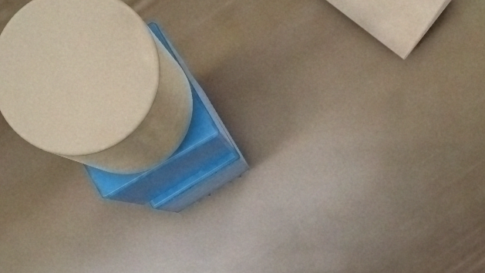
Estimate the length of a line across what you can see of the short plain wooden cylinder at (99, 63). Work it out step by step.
Actual size ≈ 2.9 cm
Edge pixels: (68, 158), (121, 0)
Apparent size = √((121 - 68)² + (158 - 0)²) = 167 px
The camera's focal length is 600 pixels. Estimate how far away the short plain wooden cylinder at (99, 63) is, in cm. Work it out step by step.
Depth = focal length × actual size / apparent size = 600 × 2.9 / 167 = 10.4 cm
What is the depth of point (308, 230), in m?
0.19
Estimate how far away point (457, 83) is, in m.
0.19
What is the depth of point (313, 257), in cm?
19.0
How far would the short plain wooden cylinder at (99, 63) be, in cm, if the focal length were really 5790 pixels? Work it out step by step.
Depth = focal length × actual size / apparent size = 5790 × 2.9 / 167 = 100.5 cm
